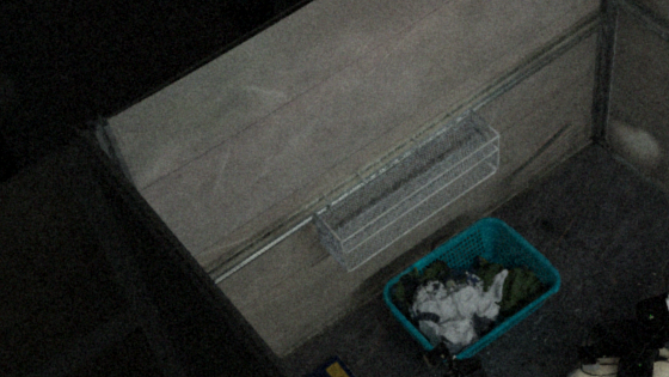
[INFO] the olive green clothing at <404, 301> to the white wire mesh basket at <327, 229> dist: 0.4 m
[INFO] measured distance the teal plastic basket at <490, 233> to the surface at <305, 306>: 0.5 m
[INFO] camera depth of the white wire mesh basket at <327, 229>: 2.4 m
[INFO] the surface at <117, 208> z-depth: 1.9 m
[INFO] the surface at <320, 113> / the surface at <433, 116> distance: 0.4 m
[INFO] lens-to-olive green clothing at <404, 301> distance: 2.6 m
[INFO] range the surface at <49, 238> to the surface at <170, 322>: 0.3 m
